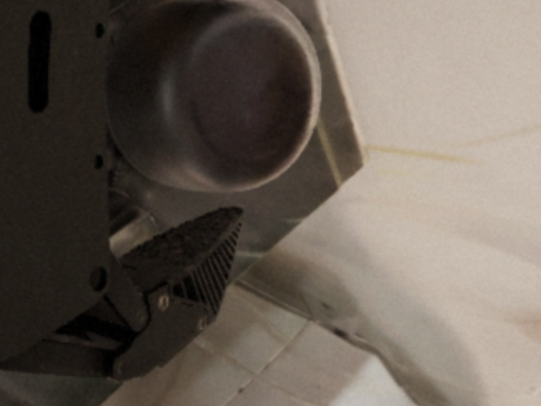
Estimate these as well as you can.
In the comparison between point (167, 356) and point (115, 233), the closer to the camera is point (167, 356).
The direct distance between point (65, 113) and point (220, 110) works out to 0.11 metres.
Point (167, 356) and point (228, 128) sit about 0.09 metres from each other.
